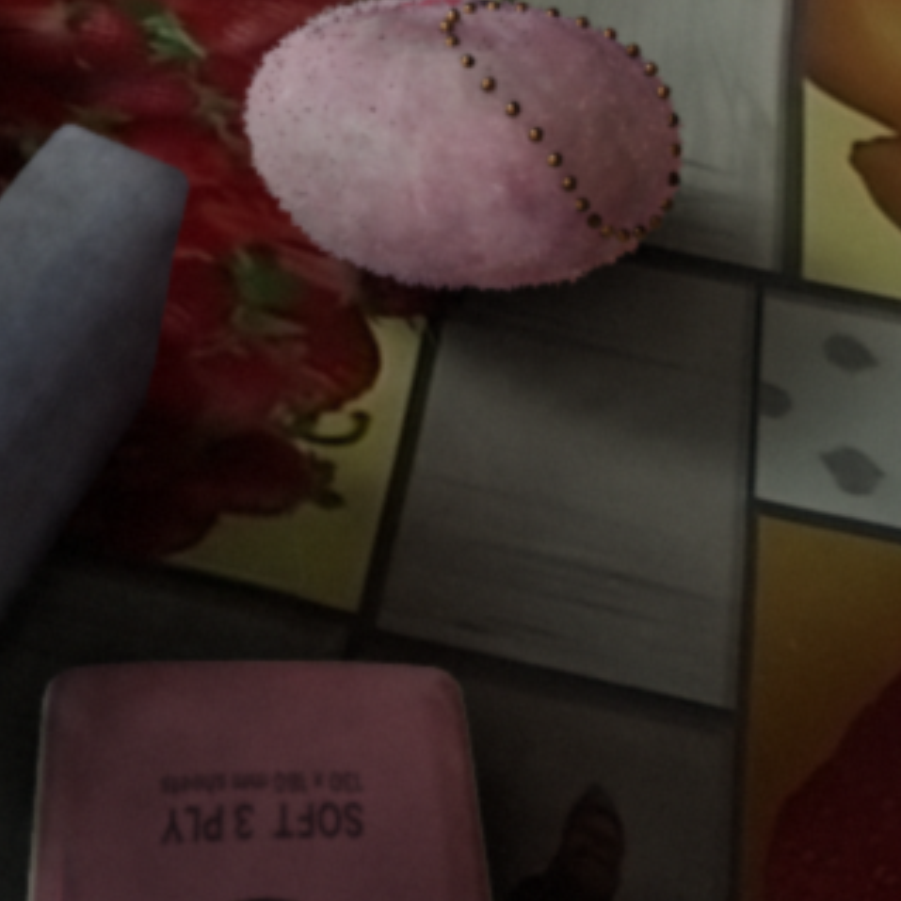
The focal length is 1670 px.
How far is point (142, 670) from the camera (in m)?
0.205
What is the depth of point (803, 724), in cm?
23.5
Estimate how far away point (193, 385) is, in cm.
26.3
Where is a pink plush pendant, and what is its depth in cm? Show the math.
Location: (422, 100)
Edge pixels: (251, 139), (679, 139)
Size in pixels = 679 - 251 = 428 px
True size ≈ 6.8 cm
Distance from the camera = focal length * true size / size in pixels = 1670 * 6.8 / 428 = 26.5 cm
